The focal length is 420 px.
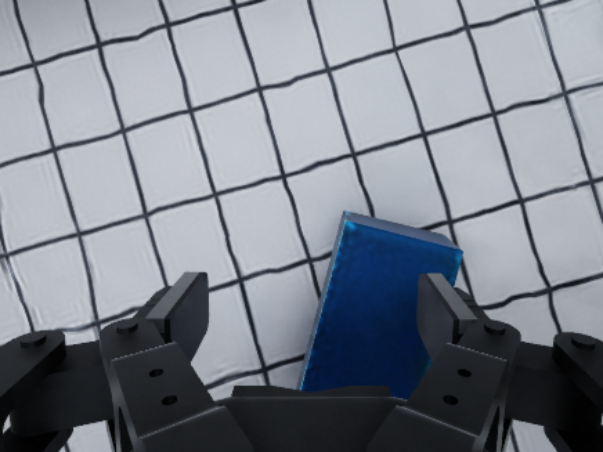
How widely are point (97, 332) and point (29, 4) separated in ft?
0.587

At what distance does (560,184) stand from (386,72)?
10.7cm

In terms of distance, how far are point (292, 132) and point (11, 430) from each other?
0.162 m

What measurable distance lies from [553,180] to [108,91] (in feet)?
0.784

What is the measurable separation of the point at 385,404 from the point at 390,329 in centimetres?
10.9

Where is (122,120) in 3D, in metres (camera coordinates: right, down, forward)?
(-0.095, -0.057, 0.228)

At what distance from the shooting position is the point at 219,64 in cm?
22.1

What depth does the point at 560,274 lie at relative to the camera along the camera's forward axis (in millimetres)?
211

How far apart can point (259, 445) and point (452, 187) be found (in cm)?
17.4

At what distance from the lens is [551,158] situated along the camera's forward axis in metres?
0.207

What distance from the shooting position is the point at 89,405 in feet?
0.339

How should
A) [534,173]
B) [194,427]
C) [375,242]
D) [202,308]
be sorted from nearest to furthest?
[194,427] < [202,308] < [375,242] < [534,173]

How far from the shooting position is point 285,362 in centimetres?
22.8

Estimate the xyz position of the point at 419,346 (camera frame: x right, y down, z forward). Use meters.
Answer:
(0.052, 0.052, 0.186)

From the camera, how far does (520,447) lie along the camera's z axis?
0.721 ft

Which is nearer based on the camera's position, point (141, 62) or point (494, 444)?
point (494, 444)

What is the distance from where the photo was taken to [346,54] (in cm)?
21.4

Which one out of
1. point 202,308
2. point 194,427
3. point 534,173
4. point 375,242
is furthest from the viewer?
point 534,173

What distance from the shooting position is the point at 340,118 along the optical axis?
0.710ft

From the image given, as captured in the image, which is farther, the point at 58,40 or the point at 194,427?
the point at 58,40

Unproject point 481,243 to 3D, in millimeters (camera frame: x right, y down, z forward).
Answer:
(94, 9, 214)

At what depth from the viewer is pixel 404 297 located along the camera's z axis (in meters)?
0.185
